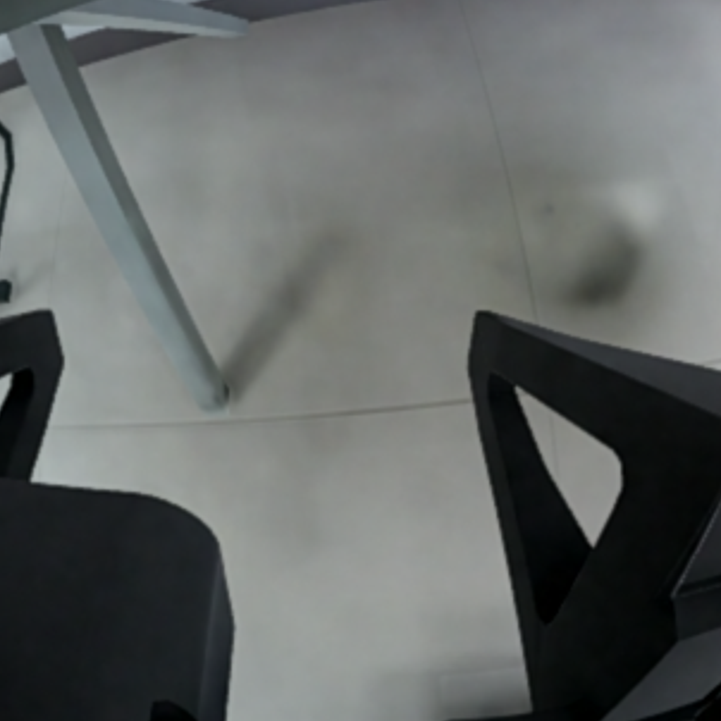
Input: Relative to the camera, is point <158, 218> nearer than point <502, 607>?
Output: Nope.
Input: Camera distance of point <37, 177>? Answer in a sentence.
Output: The camera depth at point <37, 177> is 98.9 cm.
Input: Estimate how far from the lens point <526, 540> is. Answer in a sentence.
Output: The depth of point <526, 540> is 9.4 cm.
Input: What is the distance between the camera and point <457, 5>? Answer in a sentence.
Output: Point <457, 5> is at a depth of 95.0 cm.
Input: Along the viewing direction, how far away is point <521, 521>? Answer in a sentence.
Output: Along the camera's viewing axis, point <521, 521> is 9.6 cm out.
Input: distance camera point <89, 48>
Answer in a sentence.
Output: The estimated depth of point <89, 48> from the camera is 99.7 cm.
